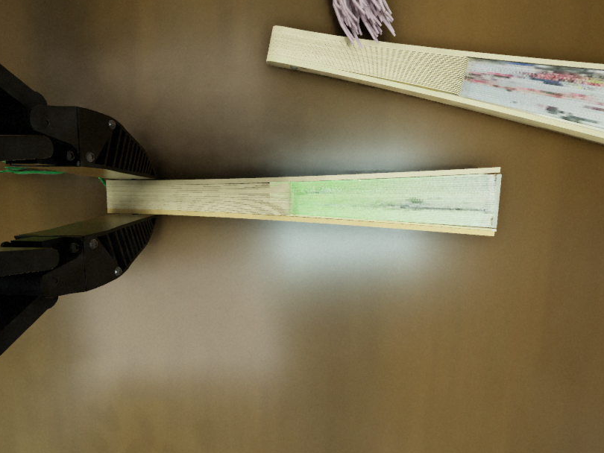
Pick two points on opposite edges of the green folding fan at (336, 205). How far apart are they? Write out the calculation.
Physical span: about 20.8 cm
Endpoints: (107, 211), (498, 201)
Apparent span = sqrt((498 - 107)^2 + (211 - 201)^2) = 391 px
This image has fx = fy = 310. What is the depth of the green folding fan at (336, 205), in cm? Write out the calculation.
Distance from the camera = focal length * physical span / apparent span = 310 * 20.8 / 391 = 16.5 cm
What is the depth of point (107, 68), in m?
0.185
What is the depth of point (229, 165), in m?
0.184
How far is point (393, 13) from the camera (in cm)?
16.8
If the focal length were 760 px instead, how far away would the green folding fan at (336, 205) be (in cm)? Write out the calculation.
Distance from the camera = focal length * physical span / apparent span = 760 * 20.8 / 391 = 40.4 cm
